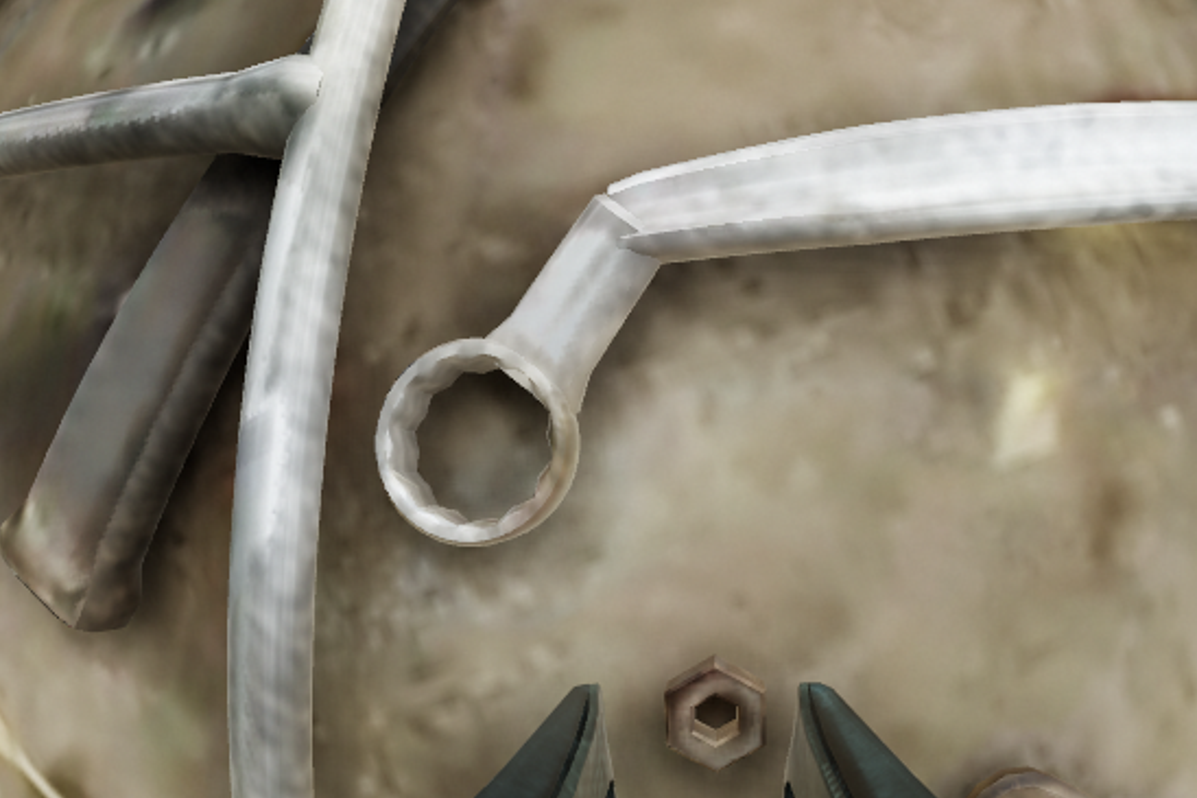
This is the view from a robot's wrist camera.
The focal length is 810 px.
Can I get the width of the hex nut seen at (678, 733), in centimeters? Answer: 1.3 centimeters wide.
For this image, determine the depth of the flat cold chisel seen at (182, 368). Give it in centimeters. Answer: Looks like 9.8 centimeters.
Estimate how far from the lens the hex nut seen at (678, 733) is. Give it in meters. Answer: I'd estimate 0.102 meters.
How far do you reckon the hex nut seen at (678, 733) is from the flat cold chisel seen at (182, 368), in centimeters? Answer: I get 8.5 centimeters.
